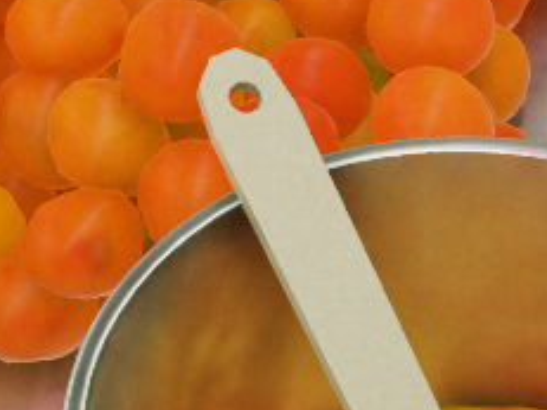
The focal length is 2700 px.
The estimated depth of pixel (375, 171) from the camera is 57.2 centimeters.
The distance from the camera to pixel (13, 306) is 63.1 centimeters.
The distance from pixel (356, 157) to pixel (541, 302) is 5.6 centimeters.
From where the picture was taken, pixel (486, 283) is about 59.3 centimeters away.
Looking through the camera, pixel (356, 157) is about 57.0 centimeters away.
In this image, the depth of pixel (541, 302) is roughly 59.3 centimeters.
The estimated distance from pixel (486, 283) to pixel (13, 306) is 11.4 centimeters.
